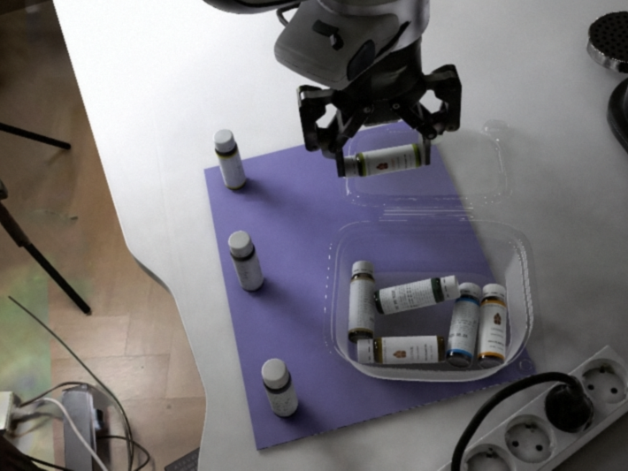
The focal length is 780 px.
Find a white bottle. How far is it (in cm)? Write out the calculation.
Pixel: (430, 353)
Edge pixels: (373, 350), (444, 348)
Span in the image = √((444 − 373)² + (350 − 348)²) = 71 px
Real span ≈ 6.3 cm
Distance from the camera = focal length × real span / span in the image = 780 × 6.3 / 71 = 69.2 cm
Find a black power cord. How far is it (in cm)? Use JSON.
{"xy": [555, 375], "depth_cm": 58.4}
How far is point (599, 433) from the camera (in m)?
0.663
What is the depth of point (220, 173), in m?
0.870
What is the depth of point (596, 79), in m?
0.910
